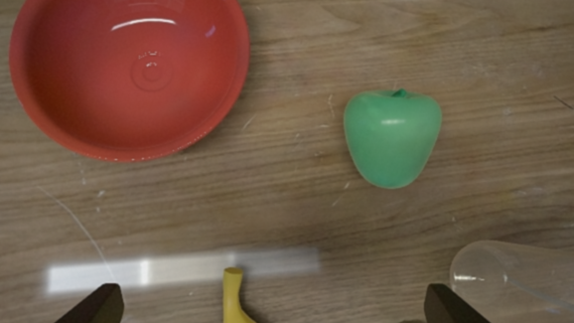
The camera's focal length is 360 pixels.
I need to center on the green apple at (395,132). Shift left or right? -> right
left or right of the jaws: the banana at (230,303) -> left
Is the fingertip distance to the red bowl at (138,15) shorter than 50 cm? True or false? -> true
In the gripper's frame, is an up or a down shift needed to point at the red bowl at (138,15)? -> up
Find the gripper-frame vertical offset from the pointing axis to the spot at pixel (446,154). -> down: 5.3 cm
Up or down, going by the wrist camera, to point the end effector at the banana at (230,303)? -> down
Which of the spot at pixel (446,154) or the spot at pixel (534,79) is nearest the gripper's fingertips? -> spot at pixel (446,154)
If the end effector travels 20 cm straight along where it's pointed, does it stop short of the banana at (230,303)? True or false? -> false
